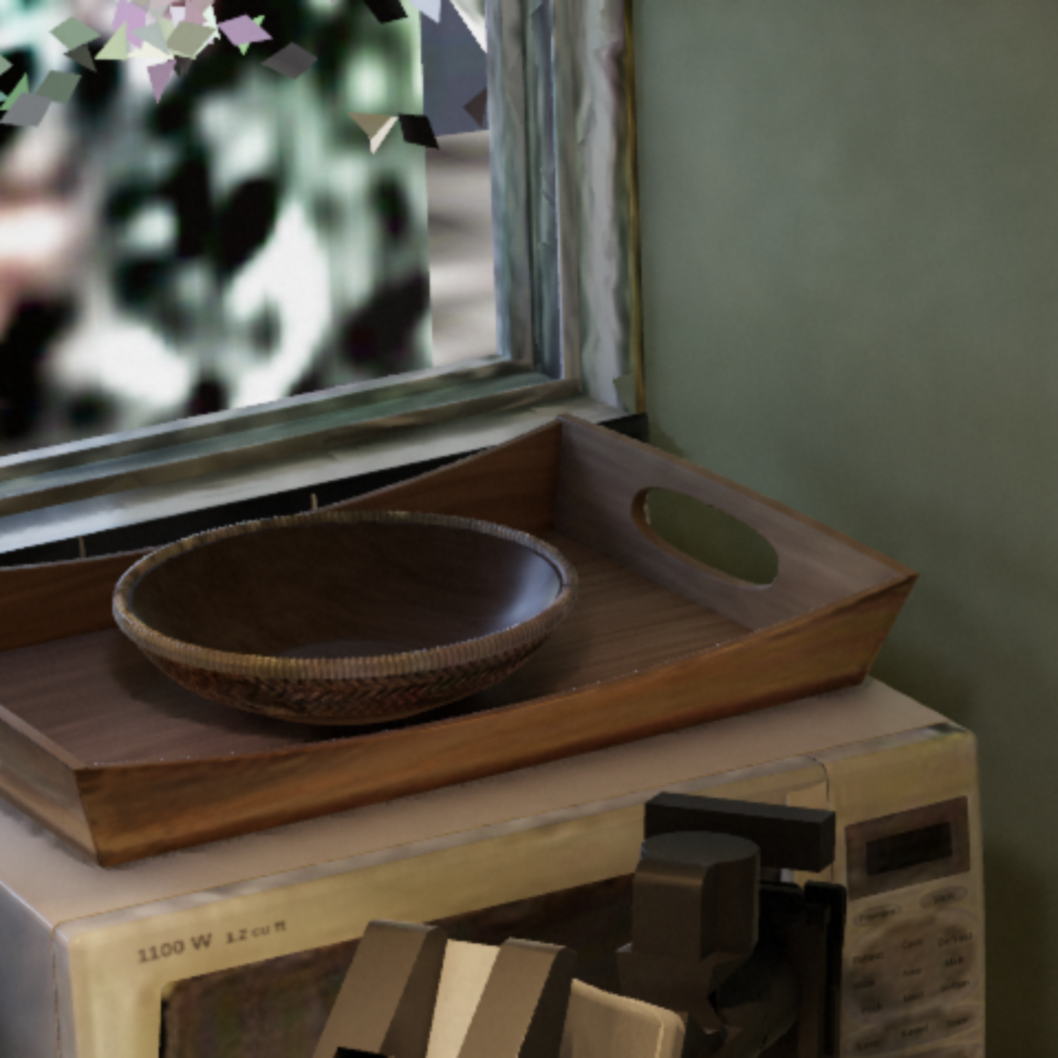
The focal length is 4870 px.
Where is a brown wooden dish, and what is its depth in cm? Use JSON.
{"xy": [338, 640], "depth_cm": 268.5}
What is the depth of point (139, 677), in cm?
267.7
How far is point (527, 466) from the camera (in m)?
2.873
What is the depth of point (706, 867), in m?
2.300
